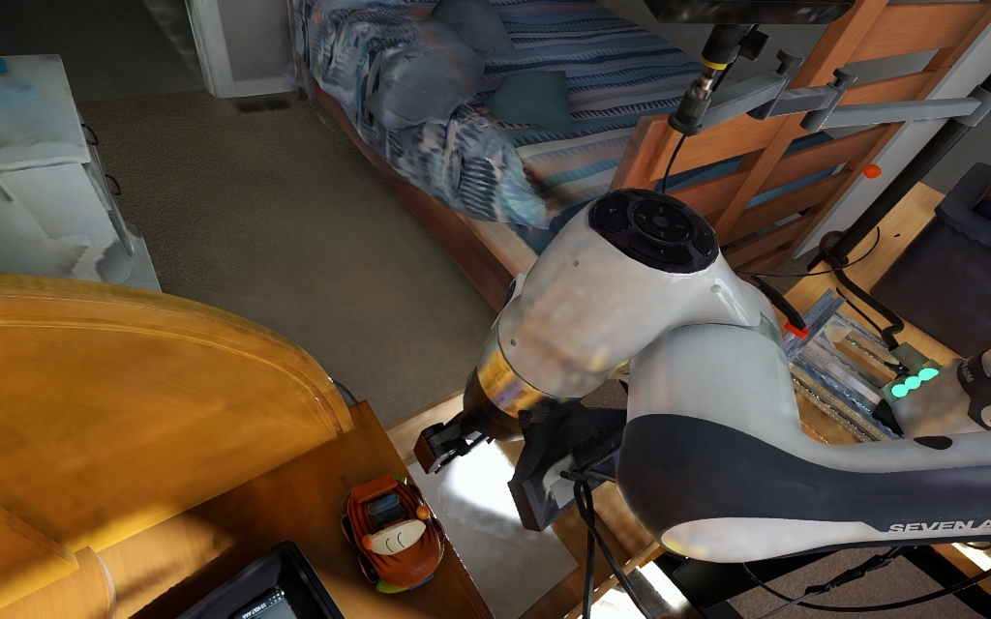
Q: What gripper opening do I need for the orange toy car at 372,519?
A: Approximately 7.6cm.
Q: What's the camera's distance to the orange toy car at 372,519?
A: Approximately 51.4cm.
